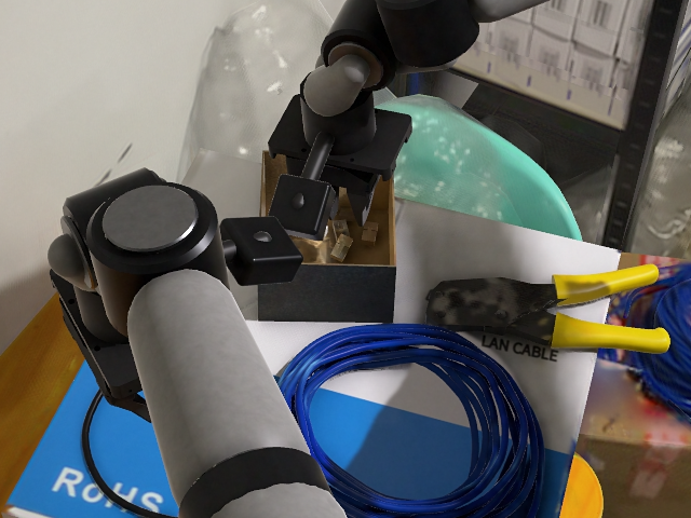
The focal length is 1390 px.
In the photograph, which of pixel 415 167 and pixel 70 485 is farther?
pixel 415 167

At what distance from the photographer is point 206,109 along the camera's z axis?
1.666m

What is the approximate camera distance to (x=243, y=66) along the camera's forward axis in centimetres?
165.2

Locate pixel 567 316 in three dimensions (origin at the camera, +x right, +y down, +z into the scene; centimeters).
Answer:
(18.6, 4.8, 116.7)

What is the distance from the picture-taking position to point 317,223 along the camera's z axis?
1035 mm

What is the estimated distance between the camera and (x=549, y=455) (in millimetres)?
1101

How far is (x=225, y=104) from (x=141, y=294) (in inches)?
40.68

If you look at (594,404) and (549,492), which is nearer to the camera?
(549,492)

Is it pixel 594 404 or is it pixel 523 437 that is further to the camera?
pixel 594 404

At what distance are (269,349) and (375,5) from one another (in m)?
0.312

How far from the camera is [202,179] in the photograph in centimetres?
128.3

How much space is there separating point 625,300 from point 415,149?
0.552 m

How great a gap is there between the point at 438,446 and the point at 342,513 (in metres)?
0.546

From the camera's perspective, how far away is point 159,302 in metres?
0.639

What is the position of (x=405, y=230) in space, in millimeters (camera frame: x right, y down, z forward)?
(54, -26, 1249)

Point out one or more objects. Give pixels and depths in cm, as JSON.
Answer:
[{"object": "small tan block", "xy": [339, 248], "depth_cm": 121.3}, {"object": "blue cable coil", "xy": [327, 355], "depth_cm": 112.5}]

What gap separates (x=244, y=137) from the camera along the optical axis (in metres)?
1.660

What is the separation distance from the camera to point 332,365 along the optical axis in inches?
45.06
